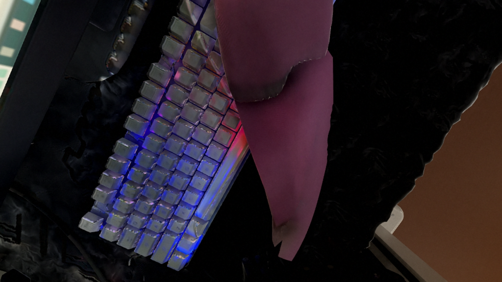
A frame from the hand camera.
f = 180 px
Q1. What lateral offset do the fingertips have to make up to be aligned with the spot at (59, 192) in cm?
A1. 28.5 centimeters left

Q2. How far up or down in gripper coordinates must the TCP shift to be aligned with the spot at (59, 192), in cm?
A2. 4.2 centimeters up

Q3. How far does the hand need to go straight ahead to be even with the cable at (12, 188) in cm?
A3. 5.6 centimeters

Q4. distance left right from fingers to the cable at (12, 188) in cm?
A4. 34.0 centimeters left

